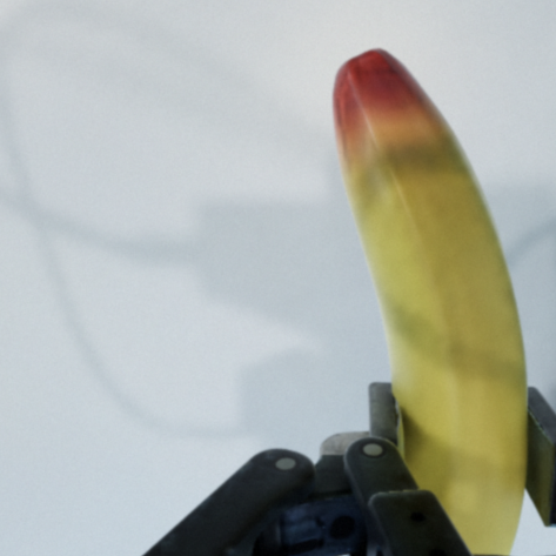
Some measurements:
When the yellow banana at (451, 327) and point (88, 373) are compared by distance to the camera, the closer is the yellow banana at (451, 327).
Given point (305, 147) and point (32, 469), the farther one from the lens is point (32, 469).
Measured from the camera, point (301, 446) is 0.296 m away.
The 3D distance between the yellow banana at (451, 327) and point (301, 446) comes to 0.187 m.
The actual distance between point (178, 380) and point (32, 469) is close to 0.096 m.
